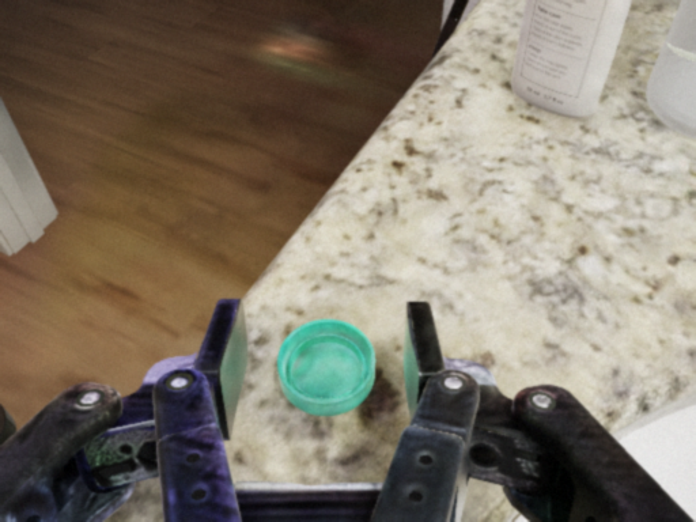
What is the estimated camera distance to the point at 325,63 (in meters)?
1.83

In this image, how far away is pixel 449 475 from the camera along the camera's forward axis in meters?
0.11

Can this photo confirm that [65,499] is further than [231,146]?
No

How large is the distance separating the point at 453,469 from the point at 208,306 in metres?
1.20

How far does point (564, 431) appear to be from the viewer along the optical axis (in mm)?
128

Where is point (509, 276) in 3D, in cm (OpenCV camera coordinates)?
(5.9, 0.6, 23.2)

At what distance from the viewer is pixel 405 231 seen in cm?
24.6

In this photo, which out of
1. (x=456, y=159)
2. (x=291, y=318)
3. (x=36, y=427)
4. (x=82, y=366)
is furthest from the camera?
(x=82, y=366)

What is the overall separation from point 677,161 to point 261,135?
1.42m

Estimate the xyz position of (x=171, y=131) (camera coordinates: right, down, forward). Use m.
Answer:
(-0.451, -0.333, 1.632)

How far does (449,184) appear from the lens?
0.26 meters

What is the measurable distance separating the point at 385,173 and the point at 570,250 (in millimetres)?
81

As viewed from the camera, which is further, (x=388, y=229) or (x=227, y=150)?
(x=227, y=150)

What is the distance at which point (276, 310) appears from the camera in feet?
0.73

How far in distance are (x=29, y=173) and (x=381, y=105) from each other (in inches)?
34.26

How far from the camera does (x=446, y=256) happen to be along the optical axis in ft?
0.78

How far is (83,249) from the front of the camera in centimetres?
137.4
